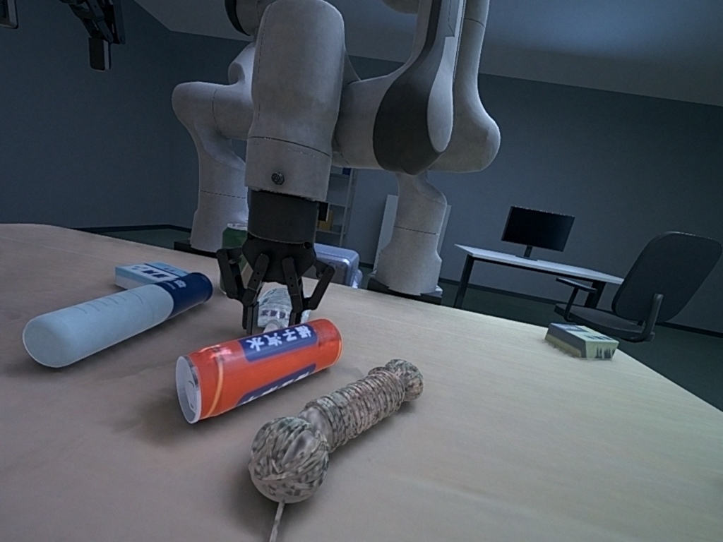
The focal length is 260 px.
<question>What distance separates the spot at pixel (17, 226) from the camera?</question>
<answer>24 inches</answer>
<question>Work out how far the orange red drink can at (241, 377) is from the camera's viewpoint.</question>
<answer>8 inches</answer>
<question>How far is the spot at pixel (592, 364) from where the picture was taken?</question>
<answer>17 inches</answer>
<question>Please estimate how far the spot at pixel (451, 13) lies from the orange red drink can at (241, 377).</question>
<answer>15 inches</answer>
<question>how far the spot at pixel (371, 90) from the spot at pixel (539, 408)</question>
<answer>15 inches</answer>
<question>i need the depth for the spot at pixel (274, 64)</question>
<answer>9 inches</answer>
